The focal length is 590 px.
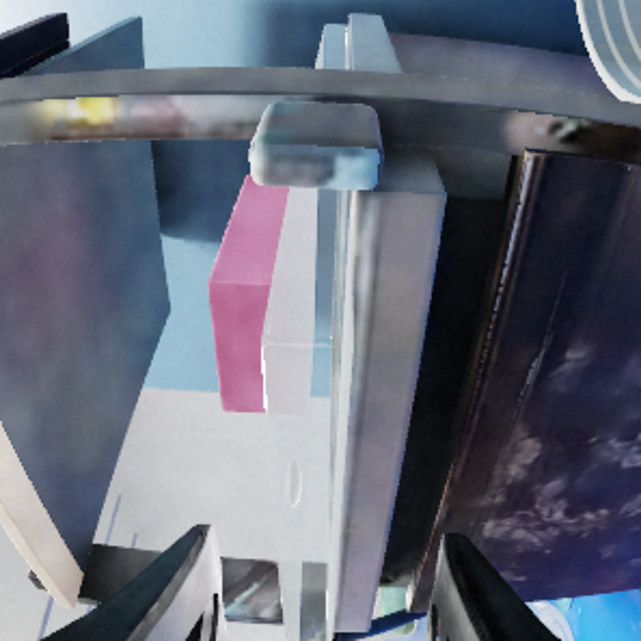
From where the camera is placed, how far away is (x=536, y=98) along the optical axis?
0.278ft

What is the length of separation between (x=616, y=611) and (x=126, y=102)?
301 millimetres

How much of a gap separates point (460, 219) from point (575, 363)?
0.037 m

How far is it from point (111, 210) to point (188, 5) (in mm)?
96

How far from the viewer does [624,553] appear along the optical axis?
0.499ft

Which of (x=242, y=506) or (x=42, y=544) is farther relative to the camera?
(x=242, y=506)

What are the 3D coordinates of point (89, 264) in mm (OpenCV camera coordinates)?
(-72, -17, 174)

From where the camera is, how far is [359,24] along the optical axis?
0.179m

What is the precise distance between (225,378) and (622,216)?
11.6cm

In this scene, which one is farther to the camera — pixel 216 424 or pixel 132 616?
pixel 216 424

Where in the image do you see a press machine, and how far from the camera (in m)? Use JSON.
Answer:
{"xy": [594, 294], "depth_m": 0.096}

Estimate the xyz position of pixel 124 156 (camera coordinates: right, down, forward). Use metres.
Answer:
(-0.070, -0.057, 0.197)

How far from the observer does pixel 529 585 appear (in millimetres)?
162

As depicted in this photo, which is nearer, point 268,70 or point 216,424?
point 268,70

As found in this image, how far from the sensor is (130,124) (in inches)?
3.21

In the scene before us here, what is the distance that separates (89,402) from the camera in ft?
0.583

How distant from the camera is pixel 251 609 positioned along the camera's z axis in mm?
162

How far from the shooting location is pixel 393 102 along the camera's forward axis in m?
0.079
